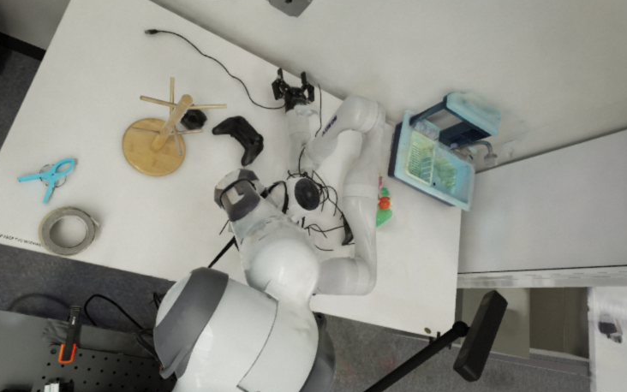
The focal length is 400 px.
The camera sees the blue clip @ 53,178 at a depth of 0.9 meters.
Measured in 3D, the distance from the blue toy kitchen sink @ 450,190 to the blue clip @ 53,178 is 1.4 meters.
Weighing the grey duct tape roll @ 74,212 against the wooden mug tree @ 166,146 for camera distance, the nearer is the grey duct tape roll.
Of the blue toy kitchen sink @ 450,190 and the black game controller @ 252,141, the more distant from the viewpoint is the blue toy kitchen sink.
